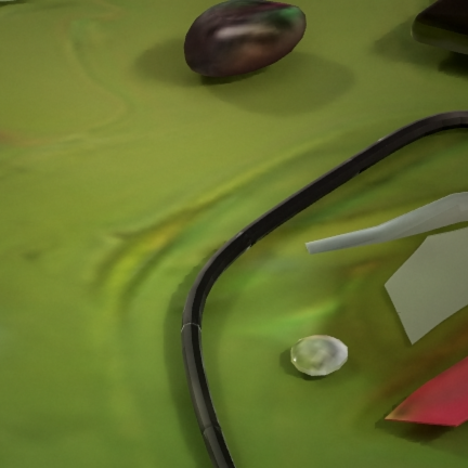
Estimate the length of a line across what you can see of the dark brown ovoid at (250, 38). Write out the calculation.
True size ≈ 2.9 cm
Edge pixels: (185, 38), (301, 38)
Apparent size = 301 − 185 = 116 px
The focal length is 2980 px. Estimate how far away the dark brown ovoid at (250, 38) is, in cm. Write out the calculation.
Distance from the camera = focal length × true size ÷ apparent size = 2980 × 2.9 ÷ 116 = 74.5 cm
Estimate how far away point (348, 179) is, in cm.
68.3
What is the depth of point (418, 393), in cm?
60.8
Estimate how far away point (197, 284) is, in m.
0.645
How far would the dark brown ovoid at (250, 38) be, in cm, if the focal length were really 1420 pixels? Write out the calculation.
Distance from the camera = focal length × true size ÷ apparent size = 1420 × 2.9 ÷ 116 = 35.5 cm
